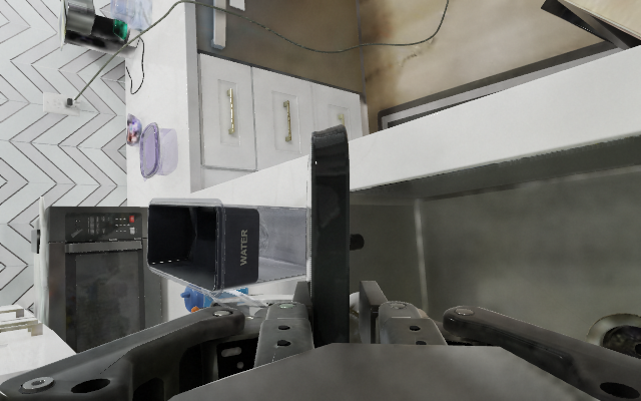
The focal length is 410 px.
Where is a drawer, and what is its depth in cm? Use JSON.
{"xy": [225, 133], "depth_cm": 135.0}
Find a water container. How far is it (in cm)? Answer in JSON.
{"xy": [182, 239], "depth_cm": 80.1}
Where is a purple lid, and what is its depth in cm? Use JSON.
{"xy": [149, 136], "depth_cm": 133.4}
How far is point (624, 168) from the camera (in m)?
0.598
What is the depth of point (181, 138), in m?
1.288
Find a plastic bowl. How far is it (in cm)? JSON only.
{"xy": [165, 148], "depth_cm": 128.1}
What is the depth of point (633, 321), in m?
0.598
